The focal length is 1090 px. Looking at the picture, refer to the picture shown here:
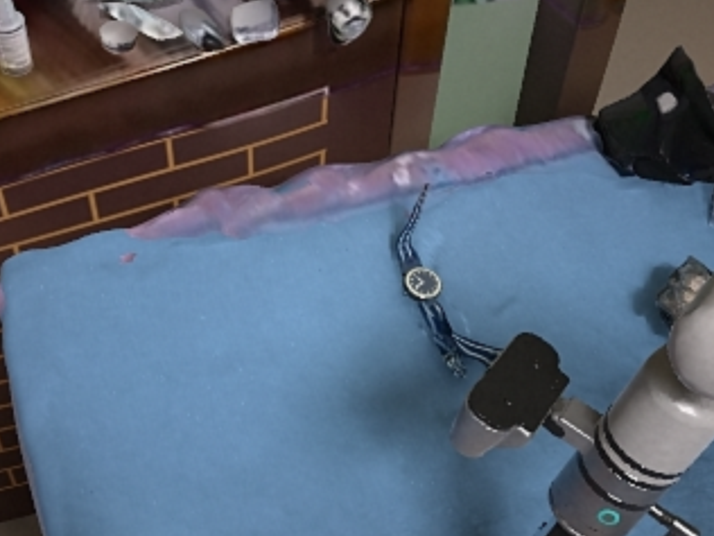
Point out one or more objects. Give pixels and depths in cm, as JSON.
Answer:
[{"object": "black crumpled cloth", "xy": [638, 130], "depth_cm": 117.6}]

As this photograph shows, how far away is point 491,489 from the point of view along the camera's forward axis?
95.6 cm

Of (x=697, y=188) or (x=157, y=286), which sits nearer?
(x=157, y=286)

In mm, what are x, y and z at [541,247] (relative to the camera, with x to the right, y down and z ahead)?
(188, -21, 1139)

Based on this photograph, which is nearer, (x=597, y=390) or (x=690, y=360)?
(x=690, y=360)

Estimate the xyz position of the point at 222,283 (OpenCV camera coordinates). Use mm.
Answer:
(-133, 16, 1072)

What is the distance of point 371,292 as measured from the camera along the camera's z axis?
1081 millimetres

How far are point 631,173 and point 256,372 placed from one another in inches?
18.91

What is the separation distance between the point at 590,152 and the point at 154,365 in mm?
537

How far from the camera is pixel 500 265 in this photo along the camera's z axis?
1116 mm

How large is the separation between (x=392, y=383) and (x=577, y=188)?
0.326 metres

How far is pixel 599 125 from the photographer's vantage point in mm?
1234

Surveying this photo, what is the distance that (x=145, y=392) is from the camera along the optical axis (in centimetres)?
99.0

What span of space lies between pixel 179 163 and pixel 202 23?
19.4 centimetres

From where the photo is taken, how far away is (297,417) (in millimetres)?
992

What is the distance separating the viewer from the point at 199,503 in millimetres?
927

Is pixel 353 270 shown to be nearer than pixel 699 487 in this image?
No

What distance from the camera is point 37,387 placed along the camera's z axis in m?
0.983
